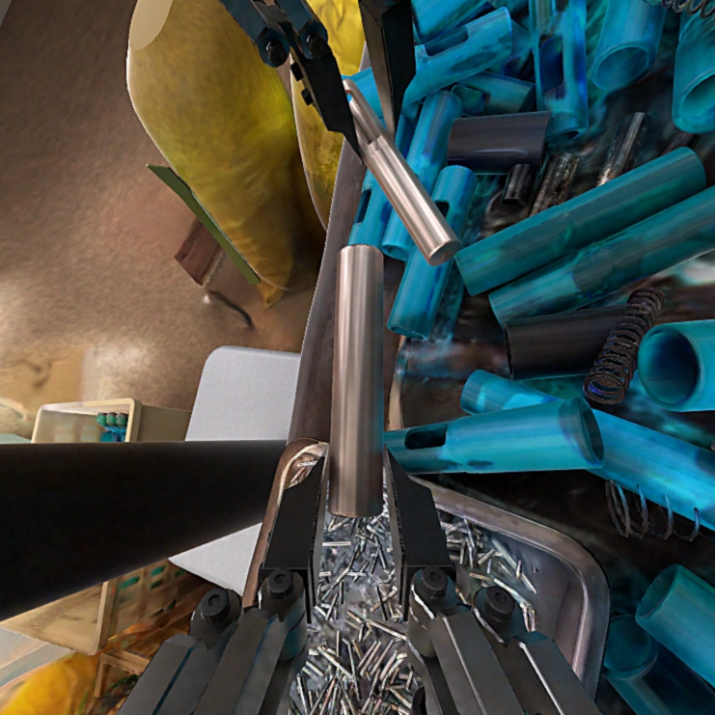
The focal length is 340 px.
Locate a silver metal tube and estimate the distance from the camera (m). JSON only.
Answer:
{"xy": [358, 386], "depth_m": 0.132}

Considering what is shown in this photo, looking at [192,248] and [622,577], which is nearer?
[622,577]

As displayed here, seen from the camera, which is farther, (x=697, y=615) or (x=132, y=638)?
(x=132, y=638)

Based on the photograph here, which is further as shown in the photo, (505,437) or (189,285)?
(189,285)

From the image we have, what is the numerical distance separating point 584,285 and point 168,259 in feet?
4.727

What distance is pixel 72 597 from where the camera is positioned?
850mm

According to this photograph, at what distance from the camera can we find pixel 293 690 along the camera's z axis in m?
0.209

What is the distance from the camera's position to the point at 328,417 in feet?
0.846

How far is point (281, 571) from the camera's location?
75 mm

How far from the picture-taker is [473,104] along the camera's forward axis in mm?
264

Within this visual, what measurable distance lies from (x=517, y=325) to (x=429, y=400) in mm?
76

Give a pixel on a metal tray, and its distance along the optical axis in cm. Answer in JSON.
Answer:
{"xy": [592, 595], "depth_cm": 14.7}

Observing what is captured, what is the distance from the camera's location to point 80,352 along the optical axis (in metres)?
1.361

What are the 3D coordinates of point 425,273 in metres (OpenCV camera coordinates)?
(0.043, -0.054, 0.218)

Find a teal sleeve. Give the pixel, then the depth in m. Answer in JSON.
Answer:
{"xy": [663, 233], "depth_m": 0.161}

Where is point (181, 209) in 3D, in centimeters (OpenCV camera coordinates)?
(-69.3, -58.3, 133.0)

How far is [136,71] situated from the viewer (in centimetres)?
58.3

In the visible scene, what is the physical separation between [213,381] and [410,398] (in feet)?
2.111

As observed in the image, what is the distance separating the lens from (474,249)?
20.3 cm

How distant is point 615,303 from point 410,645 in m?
0.198
